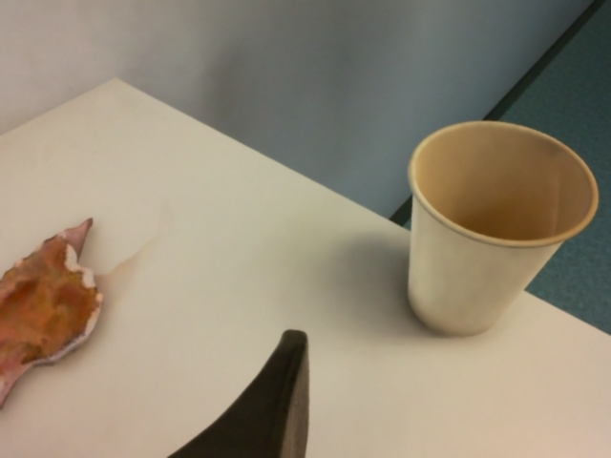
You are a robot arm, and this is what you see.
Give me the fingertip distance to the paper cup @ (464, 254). approximately 2.8 inches
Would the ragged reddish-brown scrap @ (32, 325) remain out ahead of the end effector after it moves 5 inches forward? no
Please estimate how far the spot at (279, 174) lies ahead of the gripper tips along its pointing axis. approximately 8.6 inches
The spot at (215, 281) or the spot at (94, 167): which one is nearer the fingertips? the spot at (215, 281)
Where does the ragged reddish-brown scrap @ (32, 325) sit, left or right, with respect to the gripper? left
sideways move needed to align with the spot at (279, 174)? left 3.1 inches
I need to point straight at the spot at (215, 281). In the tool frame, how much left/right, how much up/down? left 4.3 inches and down 1.8 inches
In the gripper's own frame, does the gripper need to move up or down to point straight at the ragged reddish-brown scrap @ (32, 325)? down
